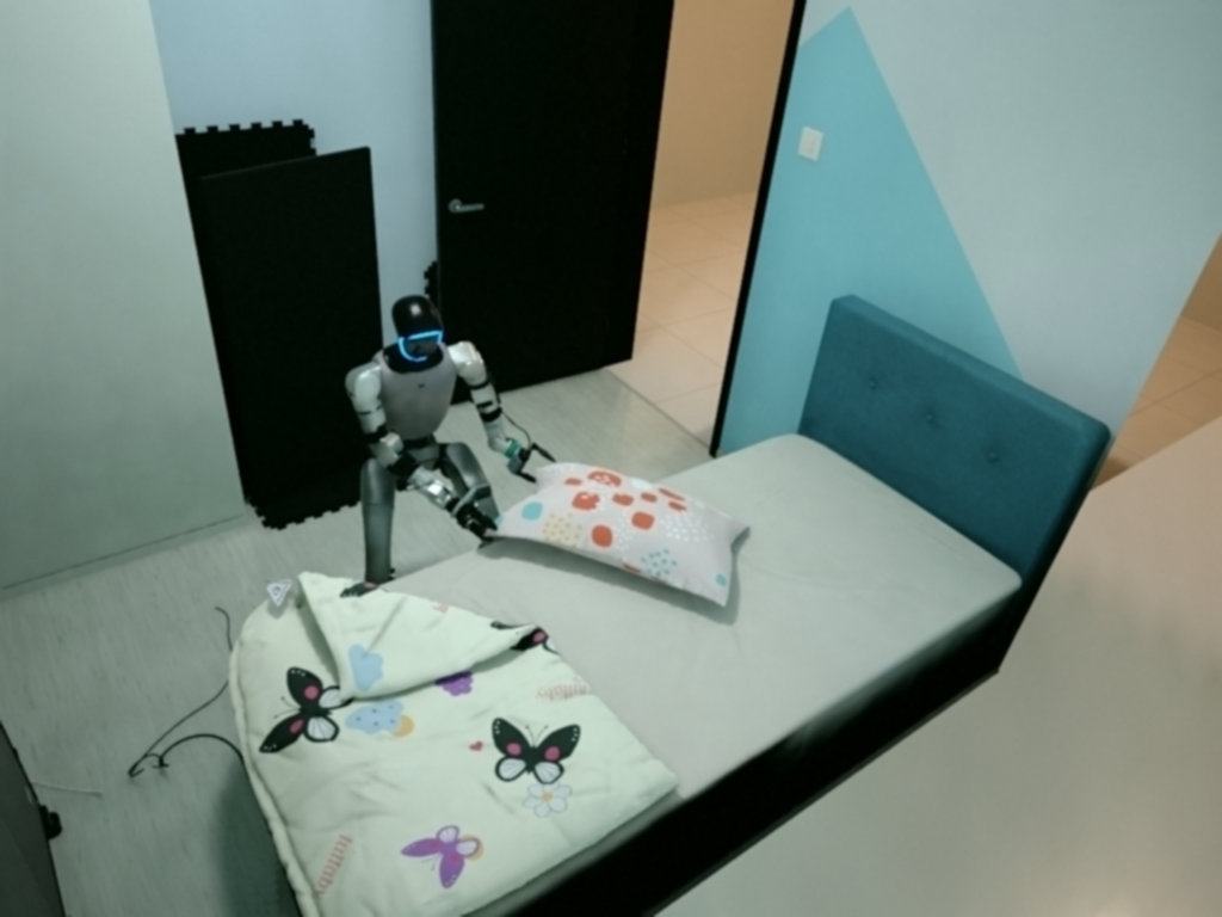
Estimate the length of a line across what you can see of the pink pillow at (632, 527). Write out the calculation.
Real size ~ 56.5 cm
Opposite edges: (528, 497), (731, 556)
Size in pixels = sqrt((731 - 528)**2 + (556 - 497)**2) = 211 px
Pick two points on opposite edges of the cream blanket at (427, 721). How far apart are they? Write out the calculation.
Real size ~ 69.3 cm
Opposite edges: (254, 791), (567, 666)
Size in pixels = sqrt((567 - 254)**2 + (791 - 666)**2) = 337 px
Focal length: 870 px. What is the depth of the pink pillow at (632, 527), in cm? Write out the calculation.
Distance from the camera = focal length * real size / size in pixels = 870 * 56.5 / 211 = 233.0 cm
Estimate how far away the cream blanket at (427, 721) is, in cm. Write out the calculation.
Distance from the camera = focal length * real size / size in pixels = 870 * 69.3 / 337 = 178.9 cm
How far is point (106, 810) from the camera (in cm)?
215.7
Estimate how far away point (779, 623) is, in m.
2.24
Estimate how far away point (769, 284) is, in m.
3.13
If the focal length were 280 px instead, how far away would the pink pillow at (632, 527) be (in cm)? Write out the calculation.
Distance from the camera = focal length * real size / size in pixels = 280 * 56.5 / 211 = 75.0 cm
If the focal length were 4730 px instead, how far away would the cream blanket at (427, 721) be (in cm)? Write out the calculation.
Distance from the camera = focal length * real size / size in pixels = 4730 * 69.3 / 337 = 972.7 cm
